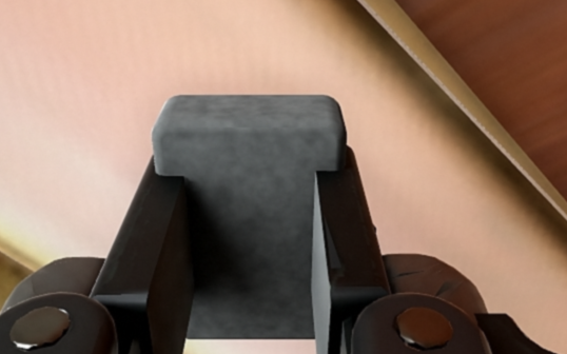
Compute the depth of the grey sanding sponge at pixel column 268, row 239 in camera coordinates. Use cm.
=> about 8.6 cm
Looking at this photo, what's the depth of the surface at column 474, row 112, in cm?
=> about 14.5 cm
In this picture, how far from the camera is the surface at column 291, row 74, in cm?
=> about 10.0 cm
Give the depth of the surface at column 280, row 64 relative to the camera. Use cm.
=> about 9.9 cm
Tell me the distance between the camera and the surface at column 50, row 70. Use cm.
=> about 9.8 cm
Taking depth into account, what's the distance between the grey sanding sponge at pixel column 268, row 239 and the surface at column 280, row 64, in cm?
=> about 3.3 cm
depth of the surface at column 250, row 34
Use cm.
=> about 9.6 cm
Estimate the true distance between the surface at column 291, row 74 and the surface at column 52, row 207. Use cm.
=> about 5.6 cm
